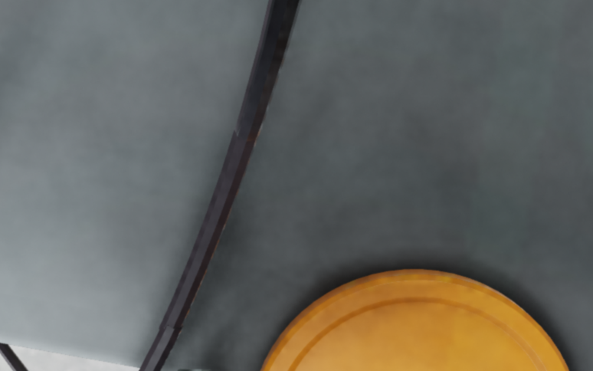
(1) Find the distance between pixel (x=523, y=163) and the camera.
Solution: About 15.5cm from the camera.
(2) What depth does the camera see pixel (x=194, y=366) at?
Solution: About 15.8cm from the camera.
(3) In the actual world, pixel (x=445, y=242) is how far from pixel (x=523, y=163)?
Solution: approx 2.3cm
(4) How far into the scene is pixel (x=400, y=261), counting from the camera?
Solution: Roughly 15.7cm from the viewpoint.
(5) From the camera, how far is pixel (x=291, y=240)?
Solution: Roughly 15.6cm.
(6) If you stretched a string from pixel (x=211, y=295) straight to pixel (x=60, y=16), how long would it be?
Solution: 6.5cm
